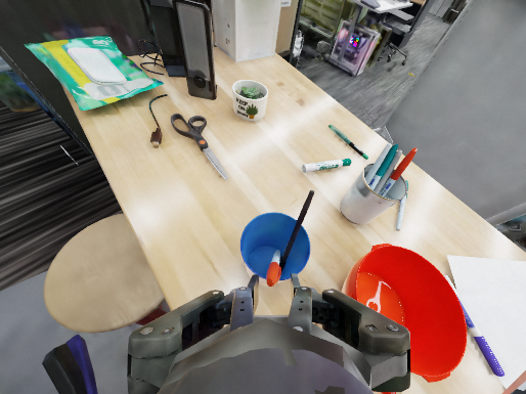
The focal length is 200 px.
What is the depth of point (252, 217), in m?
0.342
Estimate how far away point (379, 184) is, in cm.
33.3
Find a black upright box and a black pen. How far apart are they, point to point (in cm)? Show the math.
Black upright box: at (196, 53), depth ≈ 41.2 cm
Black pen: at (291, 244), depth ≈ 25.0 cm
Offset in the image plane ≈ 41.4 cm
Depth offset = 41.2 − 25.0 = 16.2 cm
Distance = √(offset in the image plane² + depth offset²) = √(41.4² + 16.2²) = 44.5 cm
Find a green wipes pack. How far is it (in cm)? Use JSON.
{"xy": [83, 59], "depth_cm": 41.3}
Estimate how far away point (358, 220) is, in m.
0.352
